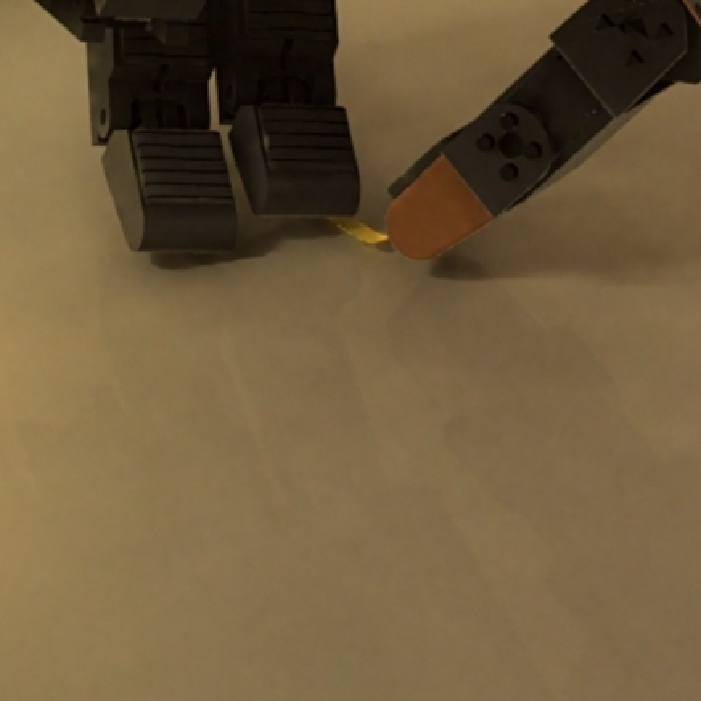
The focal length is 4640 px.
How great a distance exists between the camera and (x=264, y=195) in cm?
105.9

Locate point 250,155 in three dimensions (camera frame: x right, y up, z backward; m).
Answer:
(-0.023, 0.045, -1.069)

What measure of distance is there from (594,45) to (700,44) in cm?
2.3

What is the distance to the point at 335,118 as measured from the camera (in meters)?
1.070

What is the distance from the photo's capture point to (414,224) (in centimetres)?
104.5

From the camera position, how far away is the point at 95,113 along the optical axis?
1077mm

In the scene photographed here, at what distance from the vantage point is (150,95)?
1.079 metres

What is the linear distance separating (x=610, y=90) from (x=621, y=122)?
0.032 metres

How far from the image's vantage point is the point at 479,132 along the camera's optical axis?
40.20 inches

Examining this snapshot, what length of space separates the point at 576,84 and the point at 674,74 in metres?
0.026

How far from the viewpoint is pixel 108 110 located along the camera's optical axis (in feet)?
3.507

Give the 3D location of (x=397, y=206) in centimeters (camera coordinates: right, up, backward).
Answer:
(1.1, 3.2, -104.6)

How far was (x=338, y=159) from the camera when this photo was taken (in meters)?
1.064

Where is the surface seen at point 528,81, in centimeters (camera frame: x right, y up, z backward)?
(3.9, 5.9, -101.5)

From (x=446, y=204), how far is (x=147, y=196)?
0.069 meters

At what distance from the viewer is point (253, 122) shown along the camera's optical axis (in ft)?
3.500

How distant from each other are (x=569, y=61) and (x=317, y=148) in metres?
0.085
